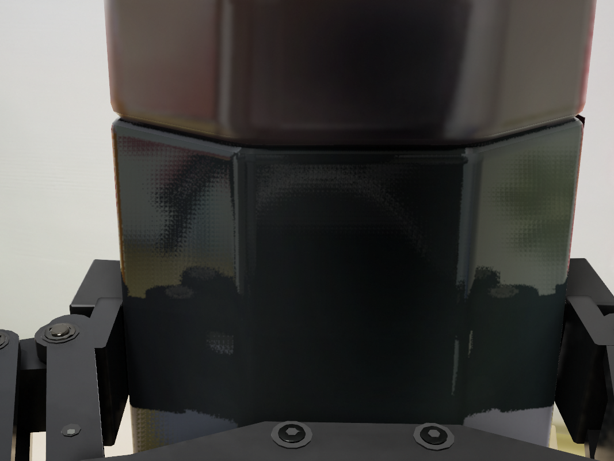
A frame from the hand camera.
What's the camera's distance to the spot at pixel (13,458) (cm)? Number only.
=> 9.9
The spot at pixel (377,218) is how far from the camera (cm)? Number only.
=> 10.3
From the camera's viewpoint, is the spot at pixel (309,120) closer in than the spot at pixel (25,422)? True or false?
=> True.
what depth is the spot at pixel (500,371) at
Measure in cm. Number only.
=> 11.8
